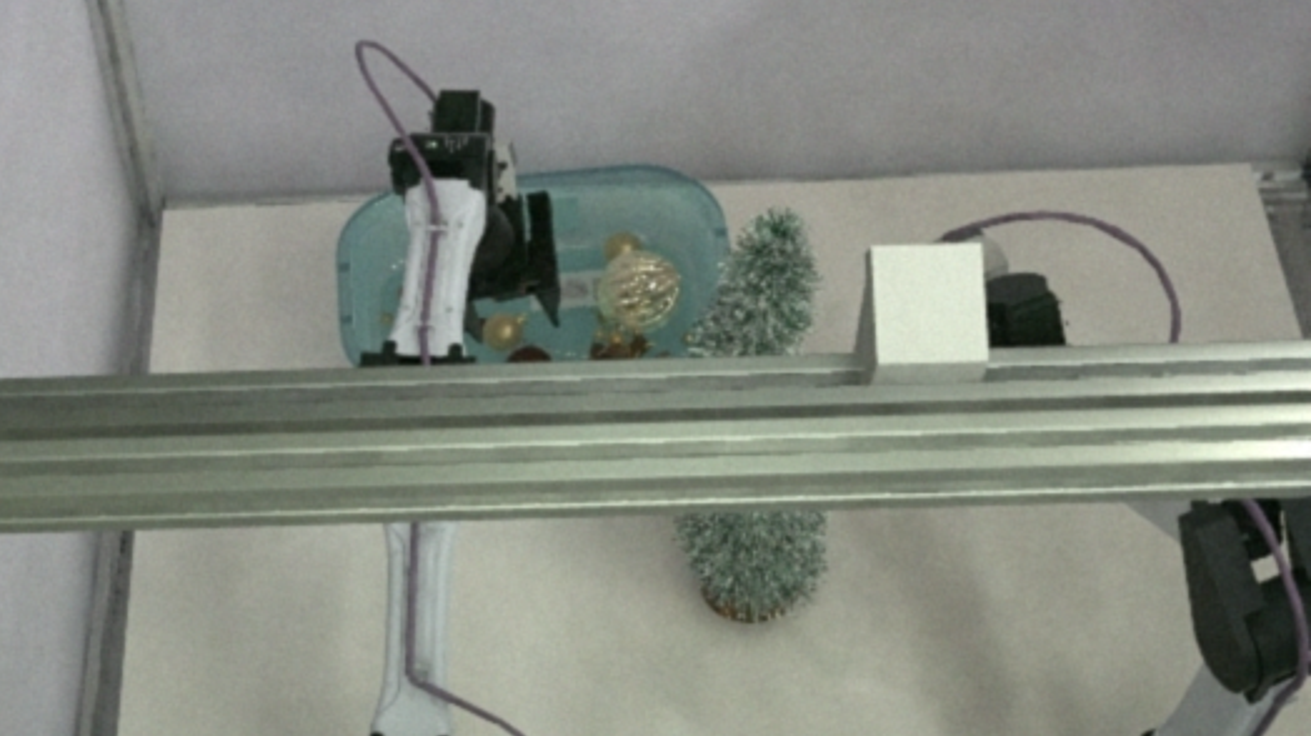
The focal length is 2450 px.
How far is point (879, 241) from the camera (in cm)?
243.4
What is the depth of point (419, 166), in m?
2.00
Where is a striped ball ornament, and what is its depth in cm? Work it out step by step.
Pixel: (629, 276)
Edges: (598, 291), (679, 291)
Size in the image = 679 - 598 = 81 px
True size: about 7.7 cm
Depth = focal length * true size / size in the image = 2450 * 7.7 / 81 = 232.9 cm
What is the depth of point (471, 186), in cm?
199.5
